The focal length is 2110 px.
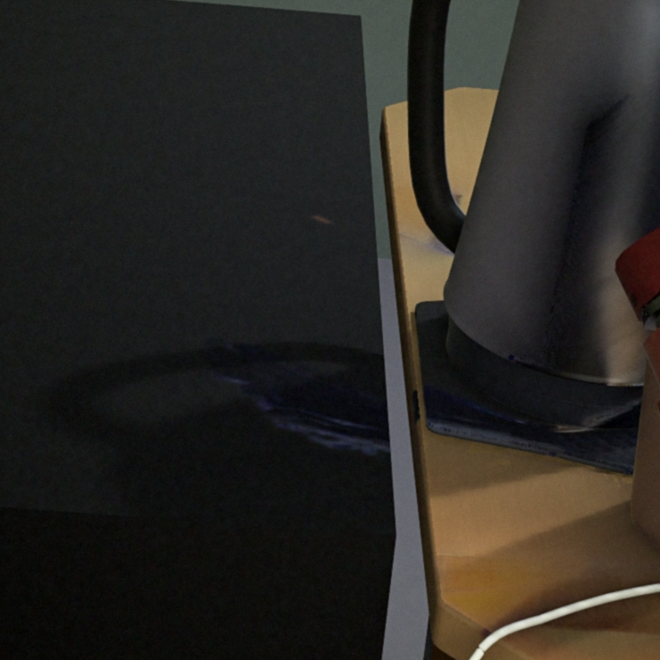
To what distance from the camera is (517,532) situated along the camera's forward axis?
36.54 inches

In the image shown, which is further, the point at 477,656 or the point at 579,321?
the point at 579,321

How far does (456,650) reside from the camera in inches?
34.25

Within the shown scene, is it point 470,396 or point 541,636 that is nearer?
point 541,636

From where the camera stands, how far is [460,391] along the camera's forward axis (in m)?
1.04

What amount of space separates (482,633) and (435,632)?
29 mm

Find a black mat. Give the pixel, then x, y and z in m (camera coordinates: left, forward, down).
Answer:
(473, 408), at (-0.070, 1.021, 0.038)

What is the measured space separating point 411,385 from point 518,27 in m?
0.19

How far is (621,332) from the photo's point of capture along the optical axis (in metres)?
0.98

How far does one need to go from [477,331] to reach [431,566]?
160 millimetres

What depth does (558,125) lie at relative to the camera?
3.199 feet

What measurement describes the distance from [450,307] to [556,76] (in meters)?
0.14

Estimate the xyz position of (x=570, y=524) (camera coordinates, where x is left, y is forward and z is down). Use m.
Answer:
(-0.107, 0.938, 0.087)

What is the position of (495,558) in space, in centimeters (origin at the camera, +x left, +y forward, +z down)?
(-7.1, 90.6, 9.9)

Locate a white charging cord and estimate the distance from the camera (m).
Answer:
[557,614], 0.864 m

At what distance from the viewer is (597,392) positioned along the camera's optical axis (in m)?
1.00

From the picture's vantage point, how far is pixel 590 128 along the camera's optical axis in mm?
966

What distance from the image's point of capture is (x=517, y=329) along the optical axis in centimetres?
100.3

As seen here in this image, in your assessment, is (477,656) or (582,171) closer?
(477,656)
